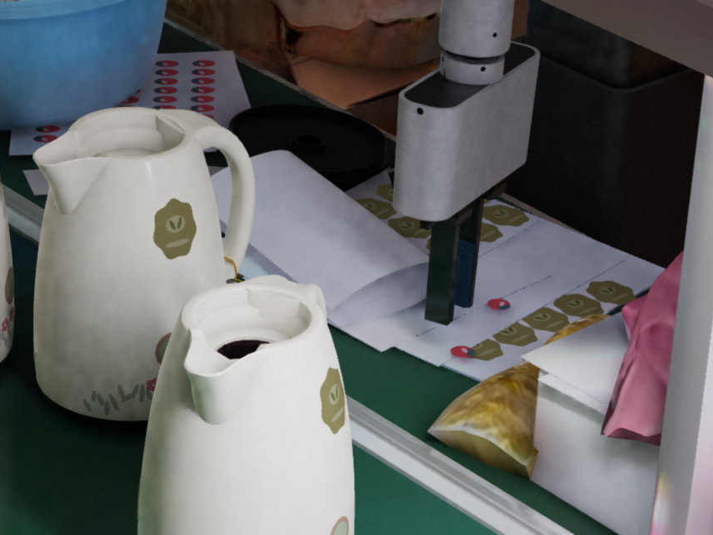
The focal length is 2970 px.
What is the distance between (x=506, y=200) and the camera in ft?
8.25

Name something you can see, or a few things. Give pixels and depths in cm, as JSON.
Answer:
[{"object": "white pitcher", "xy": [128, 210], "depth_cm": 208.3}]

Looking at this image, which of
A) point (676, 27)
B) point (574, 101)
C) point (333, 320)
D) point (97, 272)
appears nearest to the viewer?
point (676, 27)

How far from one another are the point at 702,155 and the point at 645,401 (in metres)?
0.22

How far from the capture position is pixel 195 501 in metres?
1.88

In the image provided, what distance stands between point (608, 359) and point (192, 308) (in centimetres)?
33.9

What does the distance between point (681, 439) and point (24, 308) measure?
62.2 cm

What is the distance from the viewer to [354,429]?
216.2cm

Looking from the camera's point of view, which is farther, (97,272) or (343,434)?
(97,272)

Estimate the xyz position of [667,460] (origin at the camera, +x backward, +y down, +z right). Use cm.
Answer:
(-192.4, 12.5, 20.1)

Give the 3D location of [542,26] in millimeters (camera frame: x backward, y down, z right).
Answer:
(-2517, -204, 158)

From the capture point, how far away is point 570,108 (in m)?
2.51

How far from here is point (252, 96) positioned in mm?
2682

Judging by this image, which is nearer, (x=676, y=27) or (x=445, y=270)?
(x=676, y=27)

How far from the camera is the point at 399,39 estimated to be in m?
2.85

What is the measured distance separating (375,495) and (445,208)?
21.0 cm

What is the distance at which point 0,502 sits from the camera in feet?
6.77

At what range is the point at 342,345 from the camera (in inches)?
89.78
